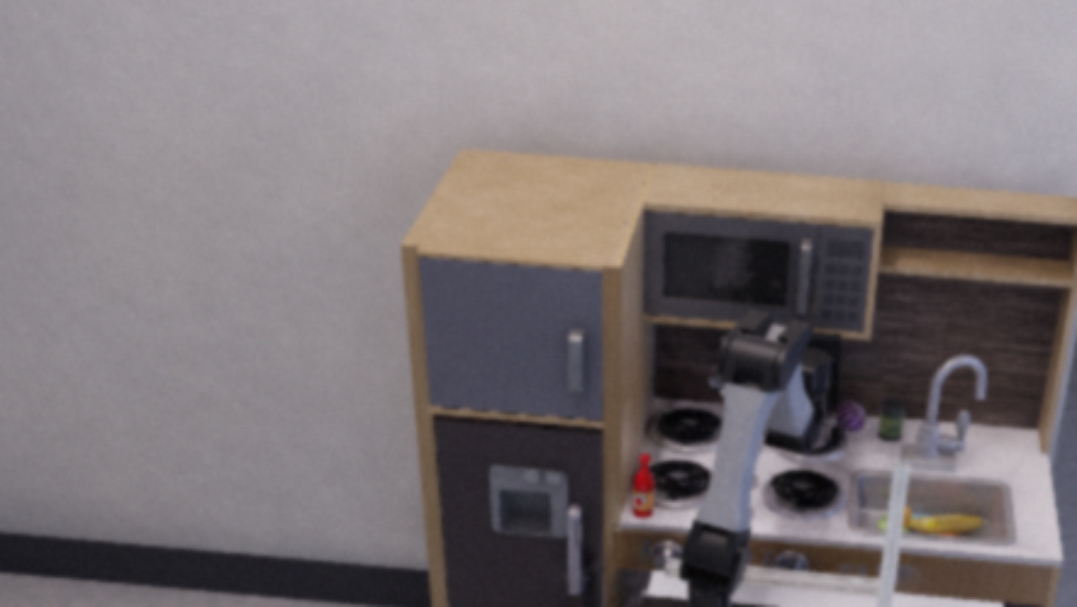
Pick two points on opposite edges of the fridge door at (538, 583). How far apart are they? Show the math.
True span ≈ 25.4 cm
Opposite edges: (448, 583), (603, 583)
Apparent span = 603 − 448 = 155 px
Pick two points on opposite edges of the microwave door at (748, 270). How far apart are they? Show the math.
True span ≈ 26.9 cm
Opposite edges: (643, 262), (815, 276)
Apparent span = √((815 − 643)² + (276 − 262)²) = 173 px
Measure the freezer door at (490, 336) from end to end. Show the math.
True span ≈ 25.9 cm
Opposite edges: (424, 331), (601, 345)
Apparent span = √((601 − 424)² + (345 − 331)²) = 178 px
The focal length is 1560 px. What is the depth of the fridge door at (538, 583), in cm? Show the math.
Distance = focal length × true span ÷ apparent span = 1560 × 25.4 ÷ 155 = 255.6 cm
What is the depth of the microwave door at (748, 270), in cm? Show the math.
Distance = focal length × true span ÷ apparent span = 1560 × 26.9 ÷ 173 = 242.6 cm
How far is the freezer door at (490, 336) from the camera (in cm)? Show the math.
Distance = focal length × true span ÷ apparent span = 1560 × 25.9 ÷ 178 = 227.0 cm
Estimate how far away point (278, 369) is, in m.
2.89
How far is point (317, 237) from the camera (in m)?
2.73
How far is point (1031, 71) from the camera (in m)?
2.46
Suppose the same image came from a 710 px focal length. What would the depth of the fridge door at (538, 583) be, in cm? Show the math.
Distance = focal length × true span ÷ apparent span = 710 × 25.4 ÷ 155 = 116.3 cm
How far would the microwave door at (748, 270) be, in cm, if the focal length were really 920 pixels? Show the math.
Distance = focal length × true span ÷ apparent span = 920 × 26.9 ÷ 173 = 143.1 cm
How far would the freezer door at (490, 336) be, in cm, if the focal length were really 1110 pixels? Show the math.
Distance = focal length × true span ÷ apparent span = 1110 × 25.9 ÷ 178 = 161.5 cm
